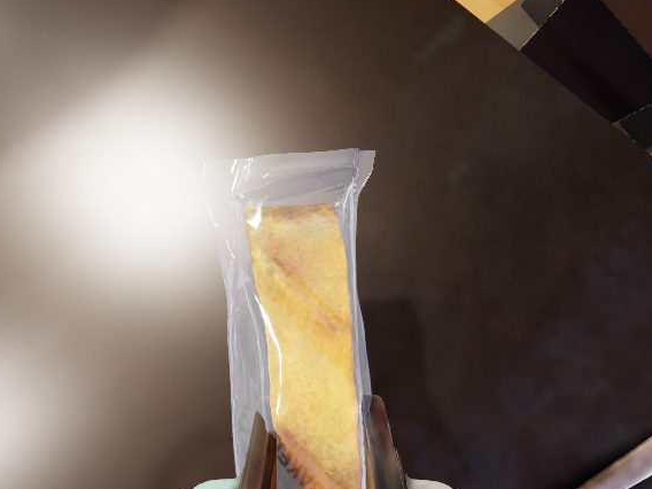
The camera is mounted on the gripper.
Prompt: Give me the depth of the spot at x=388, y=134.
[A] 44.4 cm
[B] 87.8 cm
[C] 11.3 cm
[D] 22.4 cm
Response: [D]

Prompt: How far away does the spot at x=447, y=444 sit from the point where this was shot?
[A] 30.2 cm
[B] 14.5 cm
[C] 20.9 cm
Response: [C]

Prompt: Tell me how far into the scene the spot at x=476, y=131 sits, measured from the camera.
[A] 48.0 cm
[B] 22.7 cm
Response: [B]

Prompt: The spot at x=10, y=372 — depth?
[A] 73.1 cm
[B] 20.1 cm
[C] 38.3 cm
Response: [B]

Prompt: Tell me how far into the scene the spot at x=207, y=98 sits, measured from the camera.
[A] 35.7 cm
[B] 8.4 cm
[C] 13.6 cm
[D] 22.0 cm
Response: [D]

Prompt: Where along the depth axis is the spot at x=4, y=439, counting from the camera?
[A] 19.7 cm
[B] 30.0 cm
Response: [A]

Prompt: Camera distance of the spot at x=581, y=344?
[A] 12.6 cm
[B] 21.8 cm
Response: [B]

